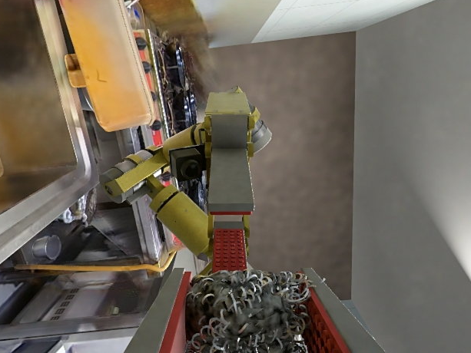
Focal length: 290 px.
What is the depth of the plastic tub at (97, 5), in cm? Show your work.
True size ≈ 12.5 cm
Edge pixels: (79, 65), (137, 48)
Size in the image = √((137 − 79)² + (65 − 48)²) = 60 px
Distance from the camera = focal length × true size ÷ size in the image = 290 × 12.5 ÷ 60 = 60.4 cm
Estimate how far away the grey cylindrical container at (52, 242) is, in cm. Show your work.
True size ≈ 11.0 cm
Edge pixels: (43, 238), (51, 260)
Size in the image = √((51 − 43)² + (260 − 238)²) = 23 px
Distance from the camera = focal length × true size ÷ size in the image = 290 × 11.0 ÷ 23 = 138.7 cm
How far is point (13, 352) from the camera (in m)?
1.080
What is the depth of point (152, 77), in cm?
108.5
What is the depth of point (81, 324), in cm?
116.0
